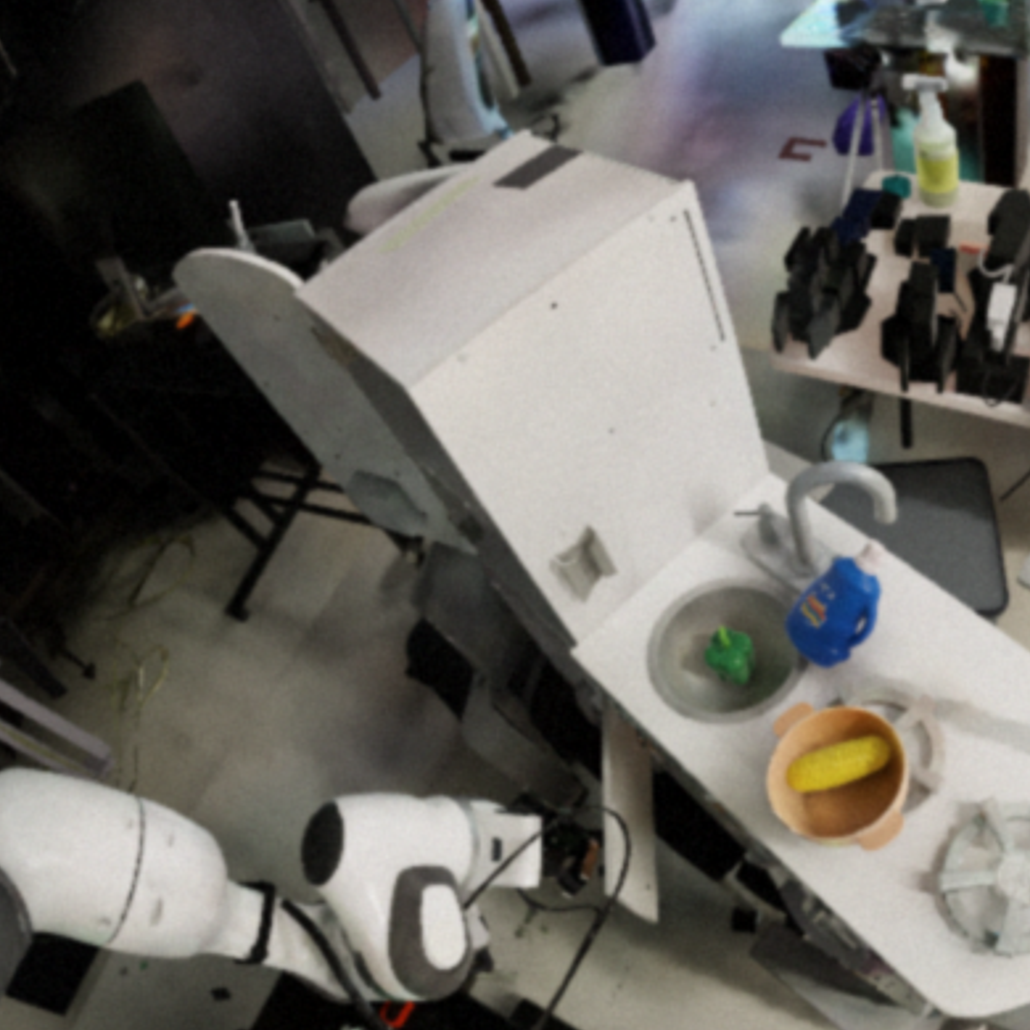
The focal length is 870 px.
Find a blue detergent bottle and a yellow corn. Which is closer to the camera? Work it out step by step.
Blue detergent bottle: pixel (822, 643), depth ≈ 77.9 cm
Yellow corn: pixel (846, 761), depth ≈ 69.9 cm
Compare the depths: 69.9 < 77.9
Closer: yellow corn
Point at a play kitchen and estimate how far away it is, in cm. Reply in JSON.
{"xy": [600, 336], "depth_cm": 68.9}
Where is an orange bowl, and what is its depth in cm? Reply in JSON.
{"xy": [796, 727], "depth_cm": 72.3}
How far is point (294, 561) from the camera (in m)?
2.378
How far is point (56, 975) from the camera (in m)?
1.771
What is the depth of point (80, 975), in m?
1.841
